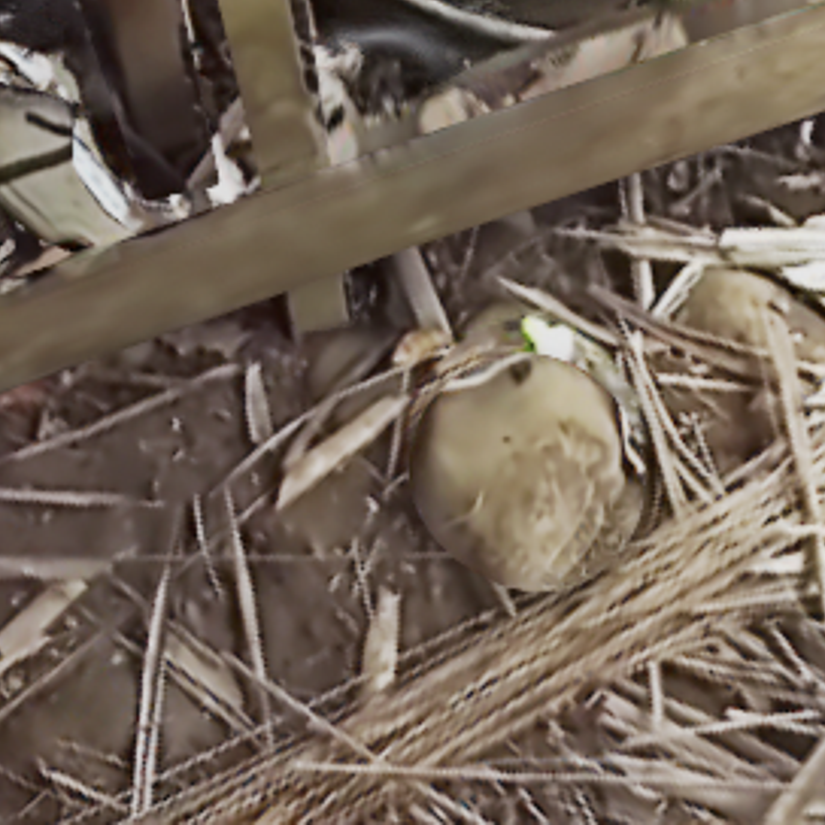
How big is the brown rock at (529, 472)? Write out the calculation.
Physical size ≈ 17.5 cm
Endpoints: (443, 386), (614, 557)
Size in pixels = √((614 − 443)² + (557 − 386)²) = 242 px
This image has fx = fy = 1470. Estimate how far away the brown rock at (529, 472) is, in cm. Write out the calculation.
Distance from the camera = focal length × physical size / size in pixels = 1470 × 17.5 / 242 = 106.3 cm
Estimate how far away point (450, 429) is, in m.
1.020
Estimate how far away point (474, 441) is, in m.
1.005
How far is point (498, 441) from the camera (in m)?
1.003
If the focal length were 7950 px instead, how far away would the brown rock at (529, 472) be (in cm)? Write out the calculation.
Distance from the camera = focal length × physical size / size in pixels = 7950 × 17.5 / 242 = 574.9 cm
